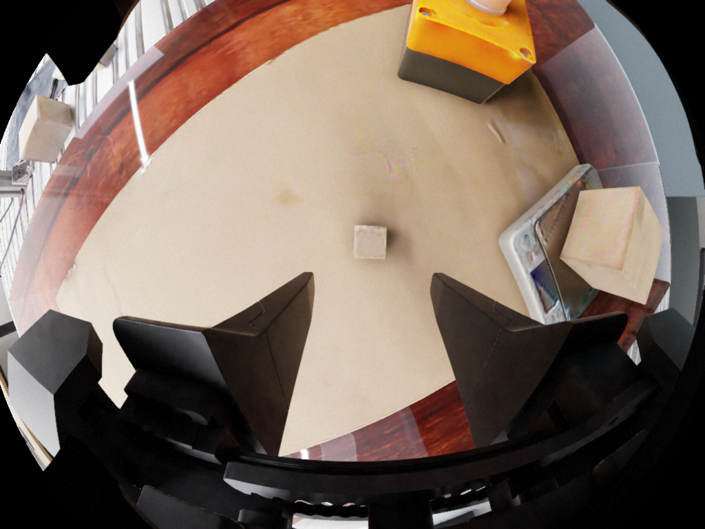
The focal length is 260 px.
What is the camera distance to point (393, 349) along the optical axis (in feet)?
0.583

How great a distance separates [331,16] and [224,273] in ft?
0.735

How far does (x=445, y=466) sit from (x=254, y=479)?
0.035 m

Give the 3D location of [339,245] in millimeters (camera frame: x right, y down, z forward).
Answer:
(-8, -12, 166)

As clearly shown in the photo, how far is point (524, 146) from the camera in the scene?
15.6 cm

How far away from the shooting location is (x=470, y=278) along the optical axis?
0.560 ft

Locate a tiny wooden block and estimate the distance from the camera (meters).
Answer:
(365, 246), 0.146 meters

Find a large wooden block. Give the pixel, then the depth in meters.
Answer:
[628, 235], 0.088 meters

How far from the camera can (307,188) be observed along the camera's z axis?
16.0cm

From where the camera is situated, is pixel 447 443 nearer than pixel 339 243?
No

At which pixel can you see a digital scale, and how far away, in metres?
(545,276), 0.153 metres

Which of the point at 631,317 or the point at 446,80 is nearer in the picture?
the point at 446,80

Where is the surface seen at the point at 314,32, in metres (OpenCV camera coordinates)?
(-0.030, -0.184, 0.144)

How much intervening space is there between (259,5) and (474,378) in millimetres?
304

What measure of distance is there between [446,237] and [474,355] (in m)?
0.108

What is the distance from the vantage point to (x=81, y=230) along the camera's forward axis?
0.162 m

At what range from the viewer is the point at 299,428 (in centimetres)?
18.9

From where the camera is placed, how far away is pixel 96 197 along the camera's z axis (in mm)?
158

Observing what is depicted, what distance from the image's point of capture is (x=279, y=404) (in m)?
0.068

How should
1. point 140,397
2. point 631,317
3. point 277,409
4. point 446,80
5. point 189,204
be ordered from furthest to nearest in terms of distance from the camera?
point 631,317 > point 189,204 > point 446,80 > point 277,409 > point 140,397
